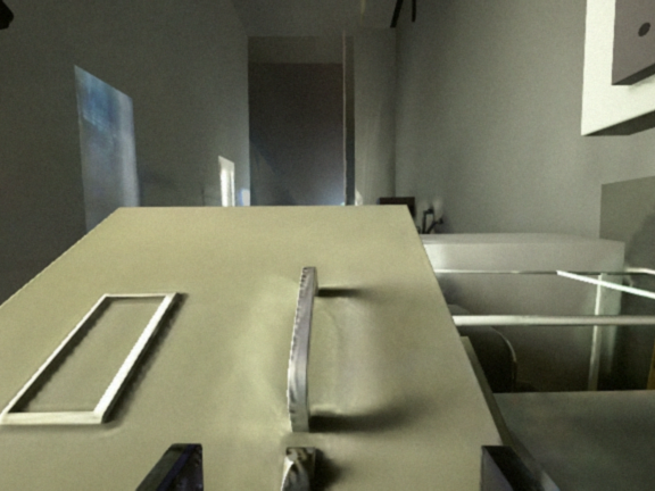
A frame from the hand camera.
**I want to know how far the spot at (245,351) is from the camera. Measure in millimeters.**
178 millimetres

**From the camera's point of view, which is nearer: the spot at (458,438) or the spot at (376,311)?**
the spot at (458,438)

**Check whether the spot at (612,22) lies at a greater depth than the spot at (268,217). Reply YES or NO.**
NO

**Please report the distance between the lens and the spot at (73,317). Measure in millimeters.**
205 millimetres

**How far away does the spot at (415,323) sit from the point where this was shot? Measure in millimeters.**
190 millimetres

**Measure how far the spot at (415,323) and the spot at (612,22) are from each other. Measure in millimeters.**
238 millimetres

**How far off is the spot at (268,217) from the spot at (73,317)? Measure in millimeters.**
162 millimetres

